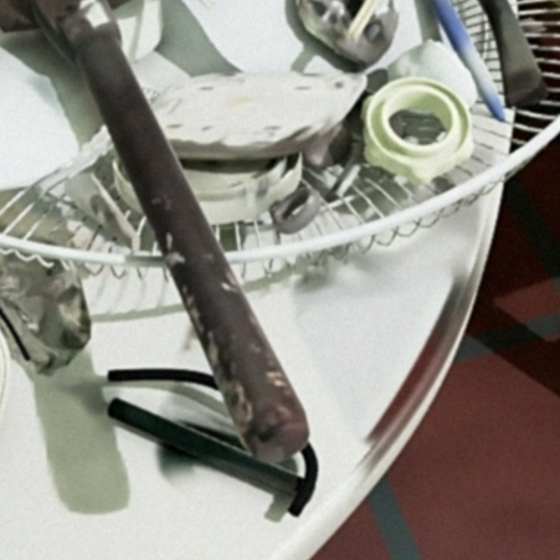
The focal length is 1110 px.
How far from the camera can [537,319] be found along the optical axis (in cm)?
136.5

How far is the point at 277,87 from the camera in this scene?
1.824 ft

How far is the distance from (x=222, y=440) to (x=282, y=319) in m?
0.068

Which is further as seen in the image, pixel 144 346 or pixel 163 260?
pixel 144 346

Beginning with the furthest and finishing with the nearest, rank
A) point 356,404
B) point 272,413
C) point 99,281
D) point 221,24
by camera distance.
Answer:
point 221,24
point 99,281
point 356,404
point 272,413

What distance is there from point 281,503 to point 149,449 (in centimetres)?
6.2

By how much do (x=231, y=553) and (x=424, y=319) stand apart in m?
0.144

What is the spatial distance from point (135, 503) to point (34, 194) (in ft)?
0.583

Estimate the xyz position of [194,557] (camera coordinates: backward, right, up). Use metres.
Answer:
(-0.442, -0.034, -0.112)

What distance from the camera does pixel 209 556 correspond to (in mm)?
443

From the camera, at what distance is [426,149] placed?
0.507 m

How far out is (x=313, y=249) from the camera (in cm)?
44.3

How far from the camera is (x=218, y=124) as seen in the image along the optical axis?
0.534 metres

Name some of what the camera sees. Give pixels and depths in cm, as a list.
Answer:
- pale green plastic ring (453, 155): 50.9 cm
- dark curved handle (523, 81): 53.8 cm
- speckled flat slab (225, 124): 53.3 cm
- white wire fan grille (246, 256): 44.0 cm

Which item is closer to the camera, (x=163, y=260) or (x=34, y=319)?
(x=163, y=260)

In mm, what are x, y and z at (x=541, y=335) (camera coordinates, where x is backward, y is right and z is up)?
(-1351, 318, -68)

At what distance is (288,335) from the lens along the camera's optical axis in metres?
0.506

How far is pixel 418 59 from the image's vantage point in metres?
0.541
